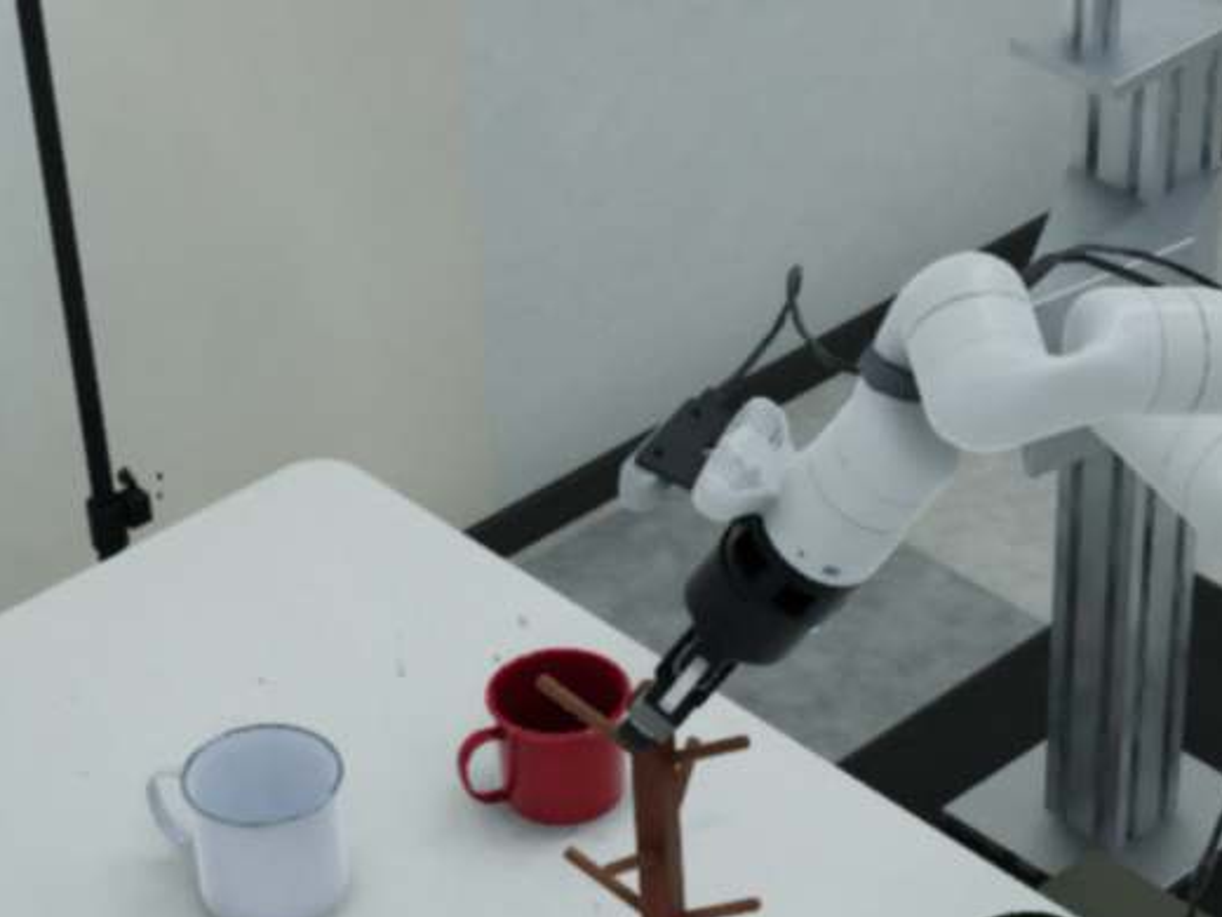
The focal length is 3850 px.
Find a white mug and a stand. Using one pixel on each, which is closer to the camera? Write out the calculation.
White mug: pixel (287, 864), depth ≈ 255.5 cm
Stand: pixel (118, 506), depth ≈ 310.2 cm
Comparison: 255.5 < 310.2
Answer: white mug
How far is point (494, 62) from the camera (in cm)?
358.9
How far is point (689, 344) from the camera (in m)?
3.982
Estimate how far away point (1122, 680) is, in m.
3.050
